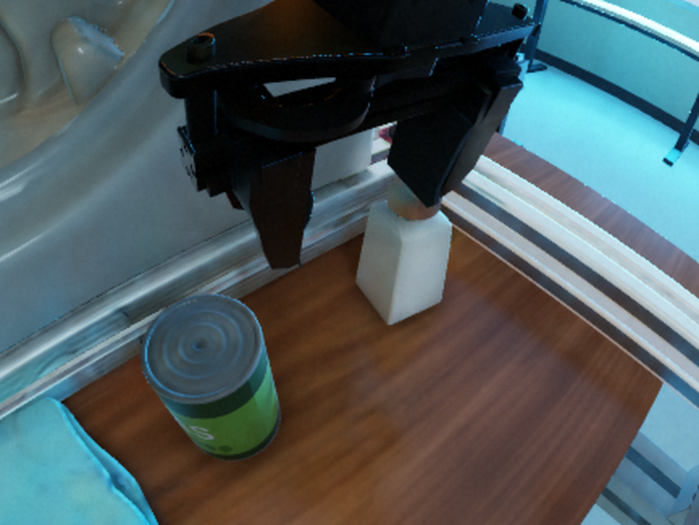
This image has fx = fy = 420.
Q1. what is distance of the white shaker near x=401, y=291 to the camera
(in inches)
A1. 8.0 inches

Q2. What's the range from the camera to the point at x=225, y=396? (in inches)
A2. 4.9 inches

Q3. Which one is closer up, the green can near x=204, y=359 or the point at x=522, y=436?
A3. The green can near x=204, y=359

